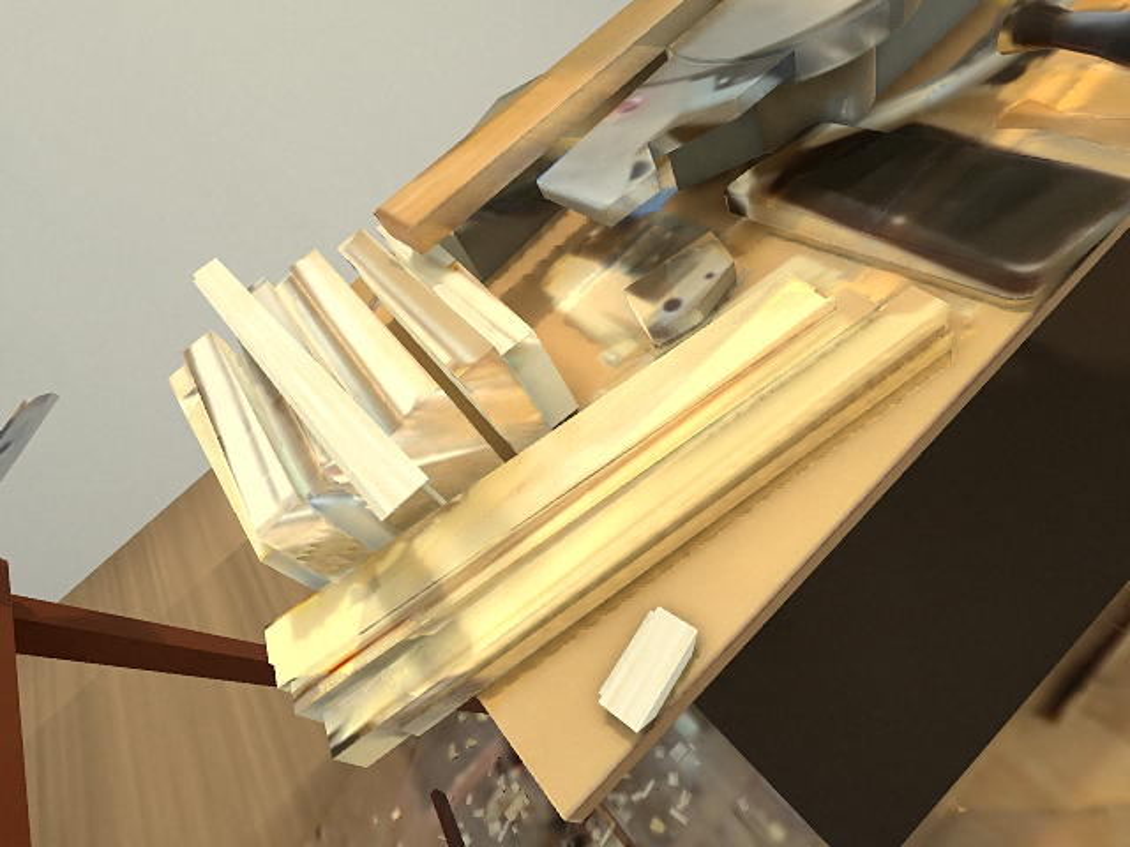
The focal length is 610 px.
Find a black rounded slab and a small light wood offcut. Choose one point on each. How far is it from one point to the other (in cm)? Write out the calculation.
Black rounded slab: at (991, 244), depth ≈ 30.6 cm
Small light wood offcut: at (648, 667), depth ≈ 25.7 cm
Difference in the image plane ≈ 26.4 cm
Depth difference = 30.6 - 25.7 = 4.9 cm
Total distance = √(difference in the image plane² + depth difference²) = √(26.4² + 4.9²) = 26.9 cm
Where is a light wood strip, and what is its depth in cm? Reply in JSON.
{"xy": [355, 436], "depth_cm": 26.6}
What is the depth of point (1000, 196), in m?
0.32
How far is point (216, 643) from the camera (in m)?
0.48
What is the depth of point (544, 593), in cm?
27.8
